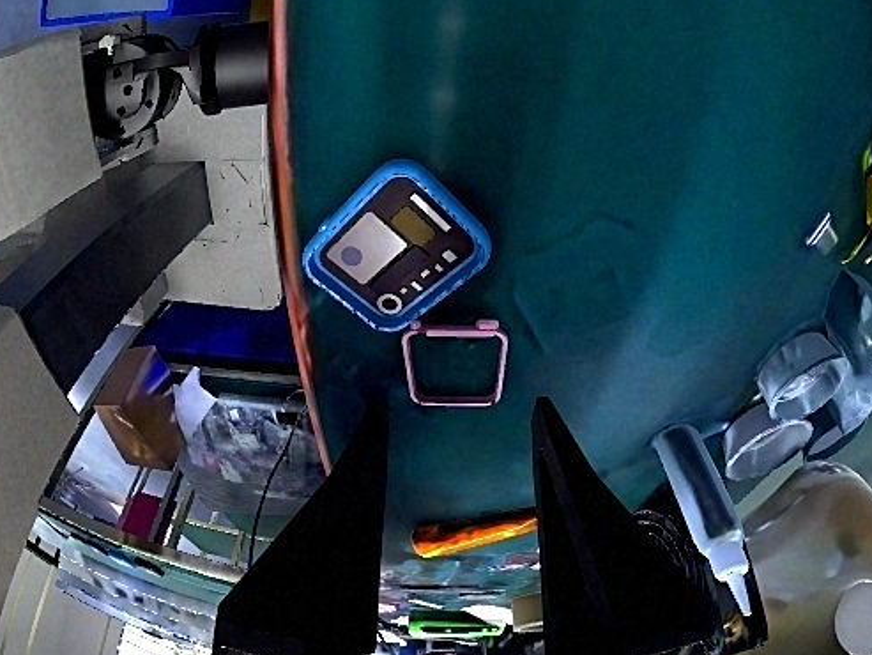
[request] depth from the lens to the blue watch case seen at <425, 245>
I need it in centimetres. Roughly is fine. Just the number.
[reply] 11
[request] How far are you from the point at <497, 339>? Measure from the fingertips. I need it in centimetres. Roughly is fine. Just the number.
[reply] 3
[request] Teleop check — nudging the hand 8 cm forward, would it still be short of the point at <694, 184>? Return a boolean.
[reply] false
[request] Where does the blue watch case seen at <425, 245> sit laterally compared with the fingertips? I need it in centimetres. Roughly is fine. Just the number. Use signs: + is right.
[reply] -1
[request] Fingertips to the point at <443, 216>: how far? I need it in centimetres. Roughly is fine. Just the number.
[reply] 6
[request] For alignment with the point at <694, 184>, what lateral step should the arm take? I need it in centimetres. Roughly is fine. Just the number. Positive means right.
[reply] +7
